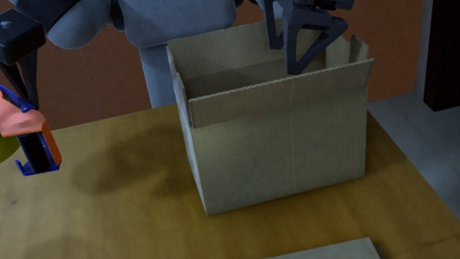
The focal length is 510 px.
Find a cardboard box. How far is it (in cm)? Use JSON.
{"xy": [249, 119], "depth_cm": 53.6}
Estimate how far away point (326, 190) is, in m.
0.606
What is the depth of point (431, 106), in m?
1.912
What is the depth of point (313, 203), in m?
0.592
